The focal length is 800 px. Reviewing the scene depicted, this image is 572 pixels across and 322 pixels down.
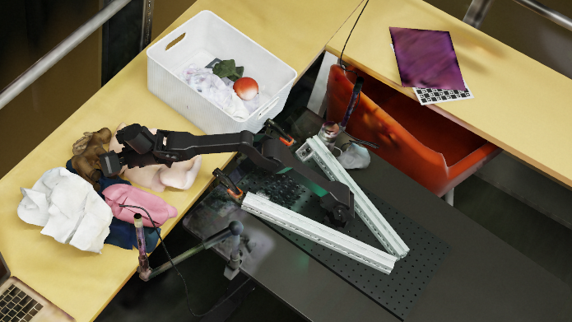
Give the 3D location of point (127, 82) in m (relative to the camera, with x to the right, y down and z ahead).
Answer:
(-0.494, -0.244, 2.517)

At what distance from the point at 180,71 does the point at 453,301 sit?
110.9cm

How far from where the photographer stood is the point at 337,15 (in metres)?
2.899

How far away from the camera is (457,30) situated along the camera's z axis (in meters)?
2.976

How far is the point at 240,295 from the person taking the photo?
9.520 ft

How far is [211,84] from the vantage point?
242.6 cm

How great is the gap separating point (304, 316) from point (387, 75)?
990 millimetres

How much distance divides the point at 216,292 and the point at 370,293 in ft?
3.031

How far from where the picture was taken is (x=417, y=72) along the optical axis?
9.151ft

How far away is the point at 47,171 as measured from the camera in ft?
7.056

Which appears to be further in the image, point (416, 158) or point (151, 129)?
point (416, 158)

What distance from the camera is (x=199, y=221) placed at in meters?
2.245

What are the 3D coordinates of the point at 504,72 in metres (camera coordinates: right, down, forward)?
(0.786, -0.320, 2.889)

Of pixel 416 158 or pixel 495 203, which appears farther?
pixel 495 203

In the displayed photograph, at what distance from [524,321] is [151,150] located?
1.145 m

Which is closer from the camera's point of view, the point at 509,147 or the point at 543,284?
the point at 543,284

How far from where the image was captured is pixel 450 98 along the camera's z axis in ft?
9.024

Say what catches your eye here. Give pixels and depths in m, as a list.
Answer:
- purple folder (414, 55): 2.840 m
- white cloth (72, 223): 2.087 m
- chequered sheet (439, 97): 2.743 m
- plush radish (223, 70): 2.524 m
